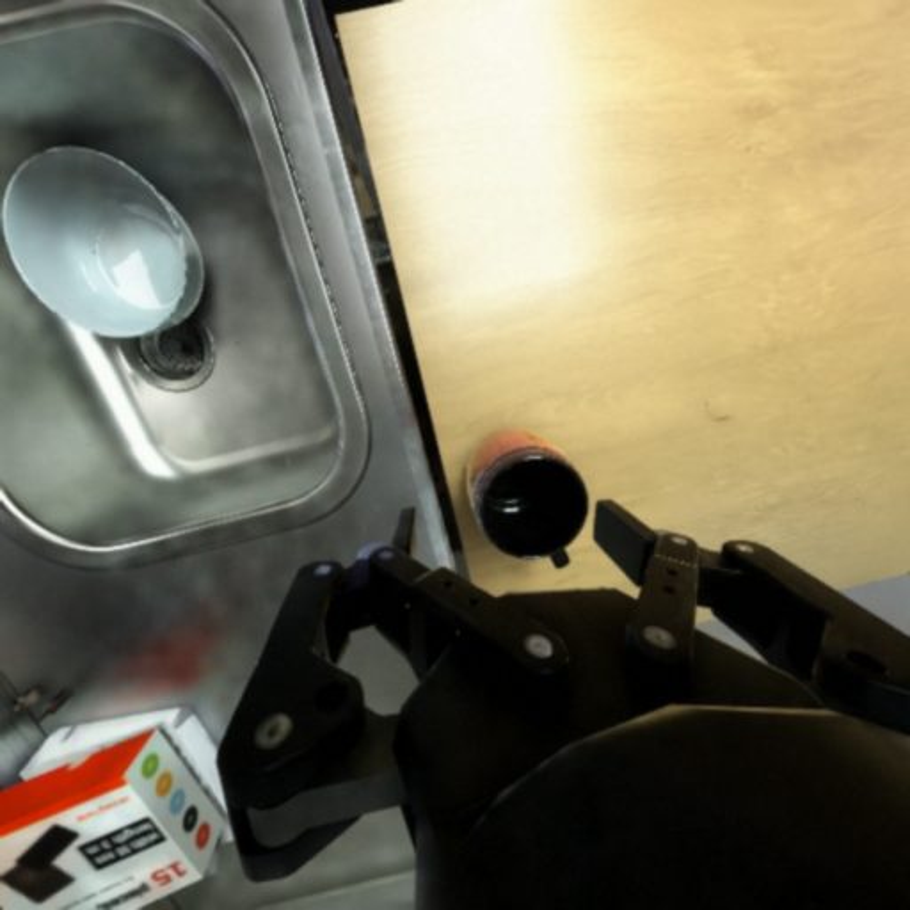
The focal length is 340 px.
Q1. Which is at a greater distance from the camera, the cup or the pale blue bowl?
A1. the pale blue bowl

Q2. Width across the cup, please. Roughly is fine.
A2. ~10 centimetres

